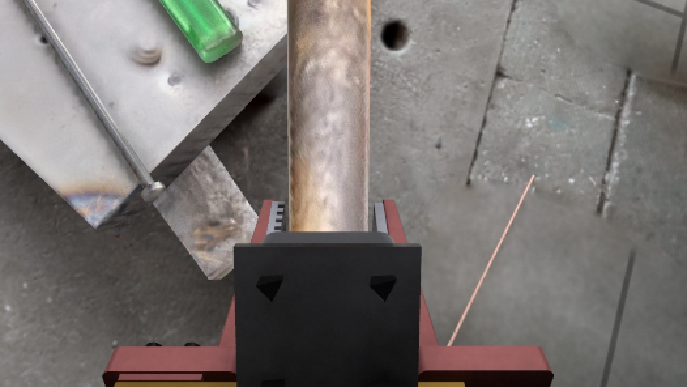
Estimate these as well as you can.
Q1. What's the camera depth reading for the thin metal rod at 82,84? Reply in plain English.
A1. It's 24.0 centimeters away.

Q2. What's the distance from my viewpoint to the small support block at 223,218? Reply in plain English.
A2. Depth: 26.5 centimeters.

Q3. Figure out the depth difference between pixel 545,378 and the closer pixel 417,302
Reply in plain English.
A3. 2.7 centimeters farther.

Q4. How much farther into the scene does pixel 191,213 lie than pixel 346,339? Reply in plain English.
A4. Pixel 191,213 is 18.7 centimeters farther back.

Q5. Which is nearer to us in this shot, pixel 307,369 or pixel 4,100? Reply in plain English.
A5. Pixel 307,369 is nearer.

Q6. 10 centimeters: is pixel 306,250 farther than that from the camera? Answer yes or no.
A6. No.

